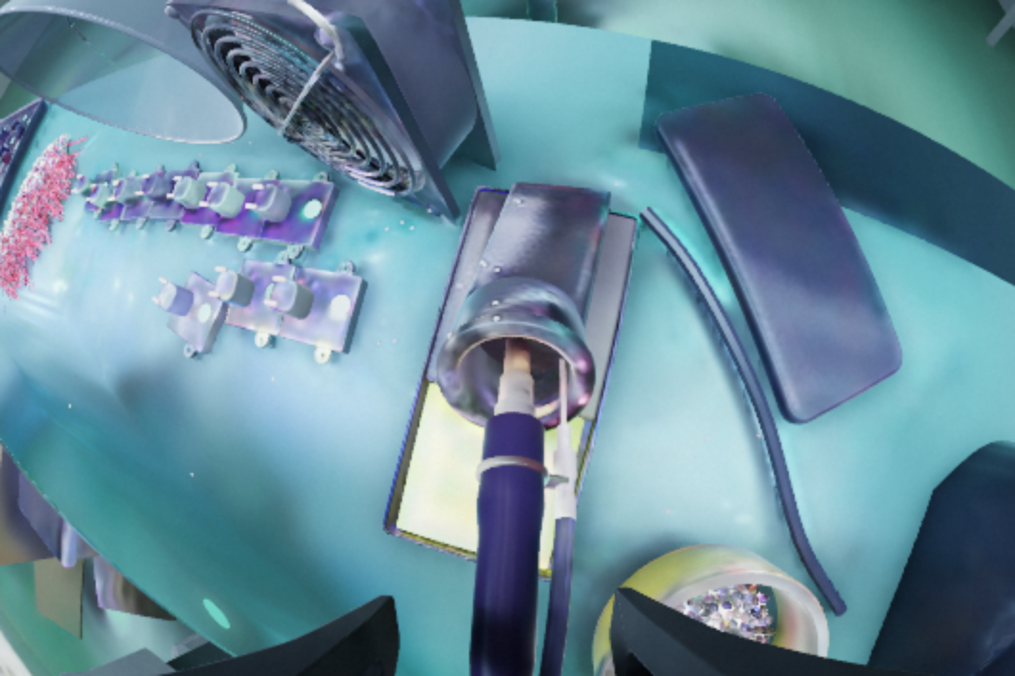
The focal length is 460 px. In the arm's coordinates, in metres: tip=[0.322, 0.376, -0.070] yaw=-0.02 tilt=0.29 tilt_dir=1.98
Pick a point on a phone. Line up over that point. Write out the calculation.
Phone: pixel (778, 225)
Going straight down, the gripper lands at: (511, 594)
Error right in the image ≈ 0.113 m
Error up in the image ≈ 0.125 m
Image right, in the arm's axes = (cos(yaw), sin(yaw)) = (cos(-0.02), sin(-0.02)) = (1.000, -0.020)
Image up, in the arm's axes = (-sin(yaw), cos(yaw)) = (0.020, 1.000)
Move = error right × image right + error up × image up = 0.113 × (1.000, -0.020) + 0.125 × (0.020, 1.000) = (0.116, 0.123) m
Target = tip + move = (0.322, 0.376) + (0.116, 0.123) = (0.438, 0.499) m
Distance to move = √(0.116² + 0.123²) = 0.169 m
Already lined up (within 0.02 m)? 0.169 ≥ 0.02, so no
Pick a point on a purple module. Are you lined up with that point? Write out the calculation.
Purple module: pixel (303, 219)
Going straight down, the gripper lands at: (511, 594)
Error right in the image ≈ -0.112 m
Error up in the image ≈ 0.138 m
Image right, in the arm's axes = (cos(yaw), sin(yaw)) = (cos(-0.02), sin(-0.02)) = (1.000, -0.020)
Image up, in the arm's axes = (-sin(yaw), cos(yaw)) = (0.020, 1.000)
Move = error right × image right + error up × image up = -0.112 × (1.000, -0.020) + 0.138 × (0.020, 1.000) = (-0.109, 0.140) m
Target = tip + move = (0.322, 0.376) + (-0.109, 0.140) = (0.213, 0.516) m
Distance to move = √((-0.109)² + 0.140²) = 0.177 m
Lined up (within 0.02 m)? 0.177 ≥ 0.02, so no
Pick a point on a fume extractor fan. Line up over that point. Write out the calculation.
Fume extractor fan: pixel (305, 31)
Going straight down, the gripper lands at: (511, 594)
Error right in the image ≈ -0.052 m
Error up in the image ≈ 0.140 m
Image right, in the arm's axes = (cos(yaw), sin(yaw)) = (cos(-0.02), sin(-0.02)) = (1.000, -0.020)
Image up, in the arm's axes = (-sin(yaw), cos(yaw)) = (0.020, 1.000)
Move = error right × image right + error up × image up = -0.052 × (1.000, -0.020) + 0.140 × (0.020, 1.000) = (-0.049, 0.141) m
Target = tip + move = (0.322, 0.376) + (-0.049, 0.141) = (0.273, 0.517) m
Distance to move = √((-0.049)² + 0.141²) = 0.149 m
Already lined up (within 0.02 m)? 0.149 ≥ 0.02, so no
